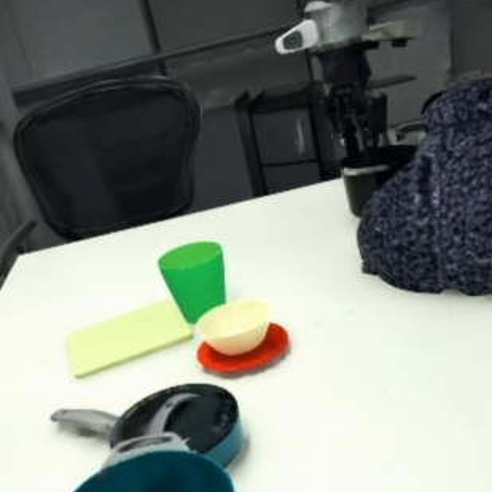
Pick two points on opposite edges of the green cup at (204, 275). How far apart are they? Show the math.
Actual size ≈ 7.0 cm
Edges: (170, 293), (224, 266)
Size in pixels = √((224 − 170)² + (293 − 266)²) = 60 px
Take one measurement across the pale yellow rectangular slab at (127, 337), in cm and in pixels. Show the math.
Actual size ≈ 13.7 cm
Edges: (70, 358), (182, 318)
Size in pixels = √((182 − 70)² + (358 − 318)²) = 119 px
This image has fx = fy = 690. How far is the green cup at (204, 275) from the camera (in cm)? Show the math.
Depth = focal length × actual size ÷ size in pixels = 690 × 7.0 ÷ 60 = 80.5 cm
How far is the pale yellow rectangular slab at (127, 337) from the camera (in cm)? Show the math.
Depth = focal length × actual size ÷ size in pixels = 690 × 13.7 ÷ 119 = 79.4 cm
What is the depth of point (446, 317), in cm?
71.1
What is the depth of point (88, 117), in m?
1.830
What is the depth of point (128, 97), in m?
1.841
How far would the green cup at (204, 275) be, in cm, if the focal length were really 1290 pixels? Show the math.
Depth = focal length × actual size ÷ size in pixels = 1290 × 7.0 ÷ 60 = 150.5 cm
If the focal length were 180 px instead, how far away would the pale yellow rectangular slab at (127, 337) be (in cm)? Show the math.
Depth = focal length × actual size ÷ size in pixels = 180 × 13.7 ÷ 119 = 20.7 cm
